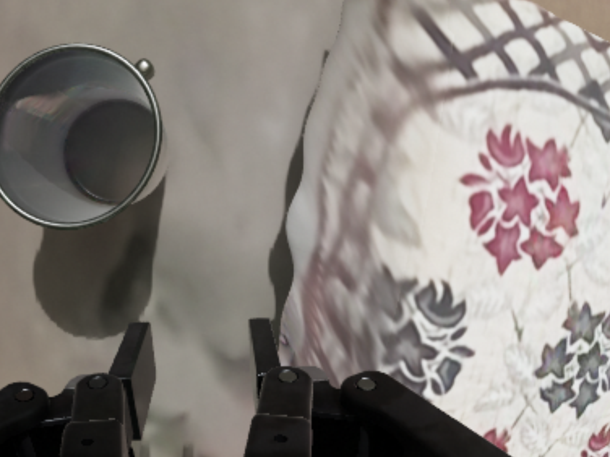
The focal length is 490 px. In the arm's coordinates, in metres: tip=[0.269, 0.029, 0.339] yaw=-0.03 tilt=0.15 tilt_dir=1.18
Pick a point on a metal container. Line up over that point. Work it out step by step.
Metal container: at (86, 159)
Spot straight below the gripper: (200, 246)
Error right in the picture ≈ -0.094 m
Error up in the picture ≈ 0.079 m
Picture right, in the arm's axes = (cos(yaw), sin(yaw)) = (cos(-0.03), sin(-0.03)) = (1.000, -0.030)
Picture up, in the arm's axes = (-sin(yaw), cos(yaw)) = (0.030, 1.000)
Move = error right × picture right + error up × picture up = -0.094 × (1.000, -0.030) + 0.079 × (0.030, 1.000) = (-0.092, 0.082) m
New position = tip + move = (0.269, 0.029) + (-0.092, 0.082) = (0.177, 0.111) m
Length of the move = √((-0.092)² + 0.082²) = 0.123 m
Lined up to begin with (within 0.02 m)? 0.123 ≥ 0.02, so no
